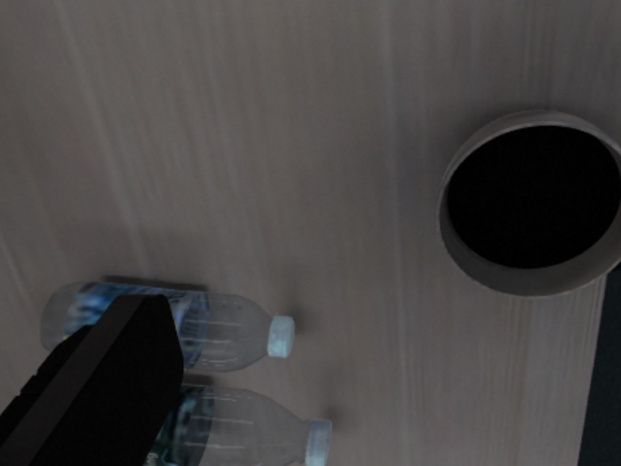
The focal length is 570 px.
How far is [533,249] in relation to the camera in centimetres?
34.3

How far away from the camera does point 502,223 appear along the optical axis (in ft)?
1.107

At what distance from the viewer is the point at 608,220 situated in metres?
0.321

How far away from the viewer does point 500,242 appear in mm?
345

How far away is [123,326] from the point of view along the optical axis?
3.94 inches

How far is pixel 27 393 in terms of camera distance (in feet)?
0.317

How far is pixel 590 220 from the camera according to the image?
32.4cm

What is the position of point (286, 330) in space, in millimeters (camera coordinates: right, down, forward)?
(-11, 67, 422)

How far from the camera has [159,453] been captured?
465 millimetres
